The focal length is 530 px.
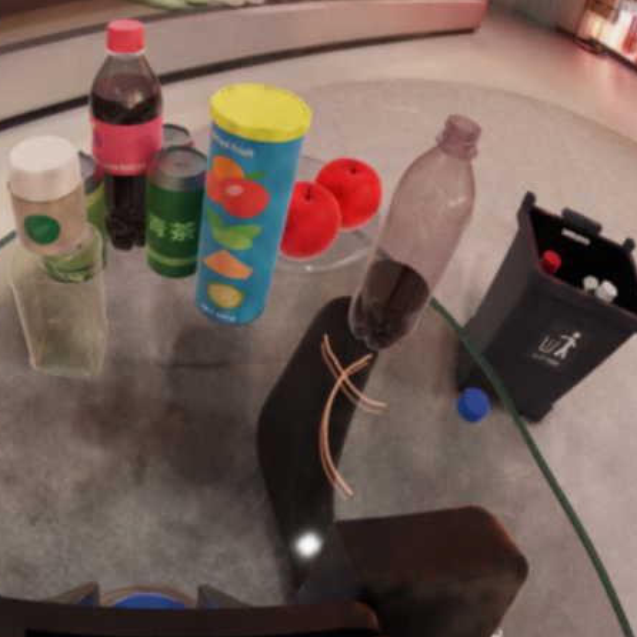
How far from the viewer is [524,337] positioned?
2.812ft

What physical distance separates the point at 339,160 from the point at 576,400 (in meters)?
0.812

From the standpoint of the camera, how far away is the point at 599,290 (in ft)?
2.711

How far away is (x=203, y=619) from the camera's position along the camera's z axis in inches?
1.45

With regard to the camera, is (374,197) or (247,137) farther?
(374,197)

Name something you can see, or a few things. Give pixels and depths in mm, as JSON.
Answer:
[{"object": "blue canister", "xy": [239, 279], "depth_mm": 428}, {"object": "black trash bin", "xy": [574, 326], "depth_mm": 809}, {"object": "clear bottle", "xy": [422, 240], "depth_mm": 391}]

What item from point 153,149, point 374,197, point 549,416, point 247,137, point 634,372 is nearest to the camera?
point 247,137

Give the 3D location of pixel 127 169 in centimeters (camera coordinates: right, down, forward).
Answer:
(-15.8, -12.8, 41.9)

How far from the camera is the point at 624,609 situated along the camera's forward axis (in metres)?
0.773

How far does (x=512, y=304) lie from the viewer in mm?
847

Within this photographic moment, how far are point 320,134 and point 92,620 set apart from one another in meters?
1.599

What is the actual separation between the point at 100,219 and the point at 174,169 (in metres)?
0.080

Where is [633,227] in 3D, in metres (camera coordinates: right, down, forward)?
(1.133, -0.283, 1.665)

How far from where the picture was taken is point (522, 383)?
0.934 meters

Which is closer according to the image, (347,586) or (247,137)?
(347,586)

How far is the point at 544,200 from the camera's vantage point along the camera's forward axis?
1.599 m

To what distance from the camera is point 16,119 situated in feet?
4.037

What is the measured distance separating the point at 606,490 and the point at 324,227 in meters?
0.834
